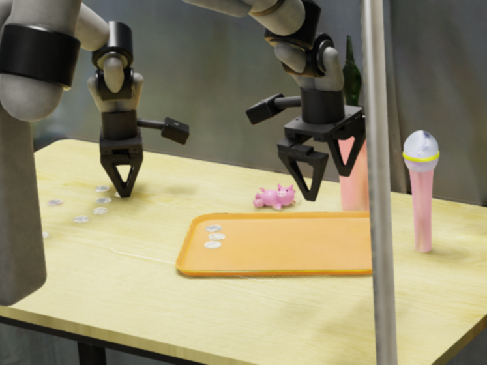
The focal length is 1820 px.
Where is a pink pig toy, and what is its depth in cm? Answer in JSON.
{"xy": [288, 198], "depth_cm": 281.2}
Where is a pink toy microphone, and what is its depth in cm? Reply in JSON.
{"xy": [418, 152], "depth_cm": 255.4}
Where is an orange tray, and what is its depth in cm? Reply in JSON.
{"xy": [266, 239], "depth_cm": 269.8}
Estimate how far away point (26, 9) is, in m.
2.198
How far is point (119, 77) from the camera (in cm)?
278.8
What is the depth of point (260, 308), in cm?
247.7
